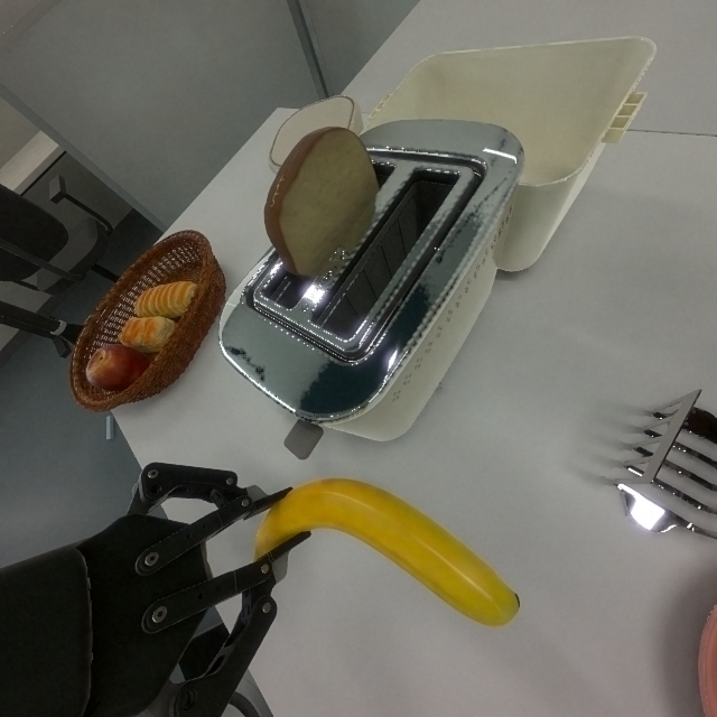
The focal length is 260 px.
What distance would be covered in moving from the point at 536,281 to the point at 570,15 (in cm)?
57.2

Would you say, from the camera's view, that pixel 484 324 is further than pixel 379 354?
Yes

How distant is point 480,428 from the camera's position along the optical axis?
0.279 metres

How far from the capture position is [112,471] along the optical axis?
57.24 inches

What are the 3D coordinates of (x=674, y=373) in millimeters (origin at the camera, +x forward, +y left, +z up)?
(244, -300, -14)

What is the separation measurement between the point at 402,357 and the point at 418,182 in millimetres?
150

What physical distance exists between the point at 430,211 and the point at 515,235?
11.0 centimetres

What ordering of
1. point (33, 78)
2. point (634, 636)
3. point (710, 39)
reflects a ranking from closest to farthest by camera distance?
1. point (634, 636)
2. point (710, 39)
3. point (33, 78)

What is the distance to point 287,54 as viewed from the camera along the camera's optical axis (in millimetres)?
1059

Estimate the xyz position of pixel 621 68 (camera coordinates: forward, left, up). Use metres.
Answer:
(0.250, -0.255, 0.281)

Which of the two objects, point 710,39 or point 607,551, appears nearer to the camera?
point 607,551

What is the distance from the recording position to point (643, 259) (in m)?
0.288

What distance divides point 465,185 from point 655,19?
61.5 cm

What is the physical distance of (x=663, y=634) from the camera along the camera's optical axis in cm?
19.3

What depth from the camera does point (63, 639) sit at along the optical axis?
0.096m

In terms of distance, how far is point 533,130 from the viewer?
1.074ft

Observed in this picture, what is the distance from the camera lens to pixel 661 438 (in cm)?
19.5
